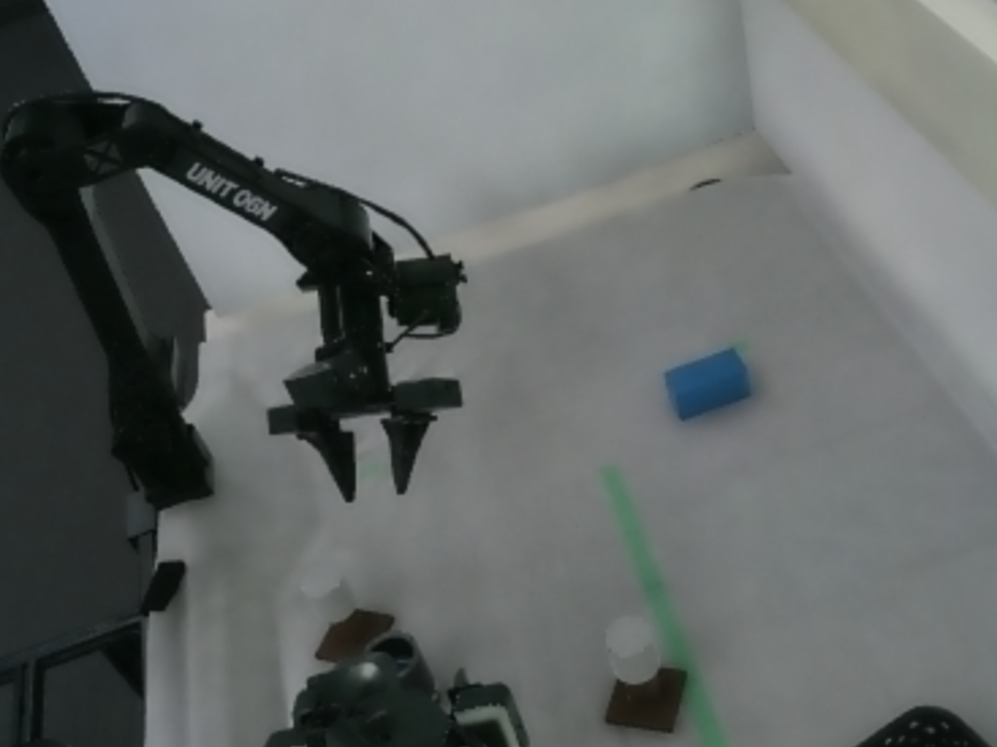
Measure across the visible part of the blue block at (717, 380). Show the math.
True size ≈ 8.7 cm
Opposite edges: (668, 398), (747, 370)
Size in the image = sqrt((747 - 668)^2 + (398 - 370)^2) = 84 px
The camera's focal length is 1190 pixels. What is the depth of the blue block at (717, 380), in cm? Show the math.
Distance = focal length * true size / size in the image = 1190 * 8.7 / 84 = 123.2 cm
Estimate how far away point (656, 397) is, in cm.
129.8
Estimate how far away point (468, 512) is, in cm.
123.9
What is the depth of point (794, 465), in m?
1.19
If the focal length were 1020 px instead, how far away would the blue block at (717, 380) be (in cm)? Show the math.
Distance = focal length * true size / size in the image = 1020 * 8.7 / 84 = 105.6 cm
